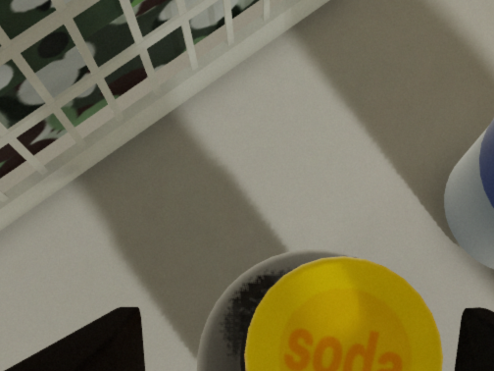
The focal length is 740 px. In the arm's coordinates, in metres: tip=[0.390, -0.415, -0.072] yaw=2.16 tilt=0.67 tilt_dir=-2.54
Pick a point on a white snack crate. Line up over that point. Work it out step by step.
White snack crate: pixel (7, 198)
Going straight down, the gripper lands at: (298, 351)
Offset right in the picture ≈ -0.100 m
Offset up in the picture ≈ 0.062 m
Picture right, in the arm's axes = (cos(yaw), sin(yaw)) = (cos(2.16), sin(2.16)) = (-0.556, 0.831)
Picture up, in the arm's axes = (-sin(yaw), cos(yaw)) = (-0.831, -0.556)
Move = offset right × picture right + offset up × picture up = -0.100 × (-0.556, 0.831) + 0.062 × (-0.831, -0.556) = (0.004, -0.118) m
New position = tip + move = (0.390, -0.415) + (0.004, -0.118) = (0.394, -0.533) m
Length of the move = √(0.004² + (-0.118)²) = 0.118 m
Already lined up (within 0.02 m)? 0.118 ≥ 0.02, so no
